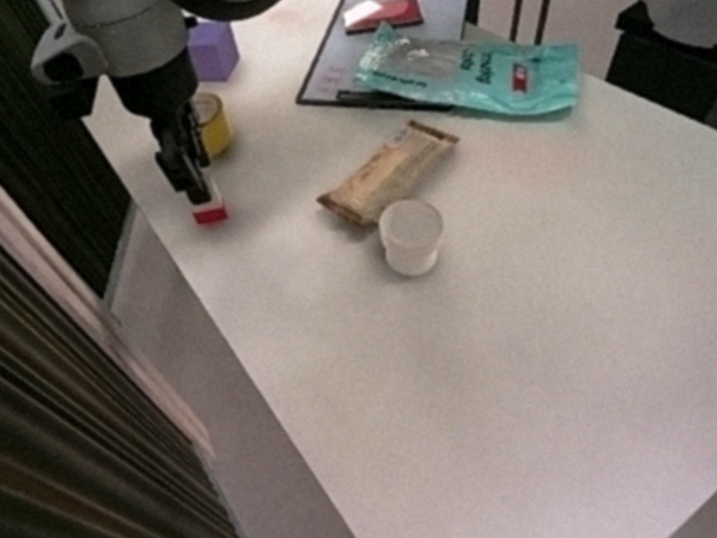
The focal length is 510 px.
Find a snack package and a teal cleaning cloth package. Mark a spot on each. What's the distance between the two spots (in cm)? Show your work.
Snack package: at (369, 200), depth: about 54.1 cm
Teal cleaning cloth package: at (422, 60), depth: about 68.8 cm
Gap in the image plane: about 21.5 cm
Depth gap = 68.8 - 54.1 = 14.7 cm
Total distance = sqrt(gap in the image plane^2 + depth gap^2) = sqrt(21.5^2 + 14.7^2) = 26.0 cm
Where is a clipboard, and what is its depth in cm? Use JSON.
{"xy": [386, 98], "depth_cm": 68.1}
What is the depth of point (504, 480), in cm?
37.8
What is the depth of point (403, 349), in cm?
45.9
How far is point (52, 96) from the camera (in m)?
0.417
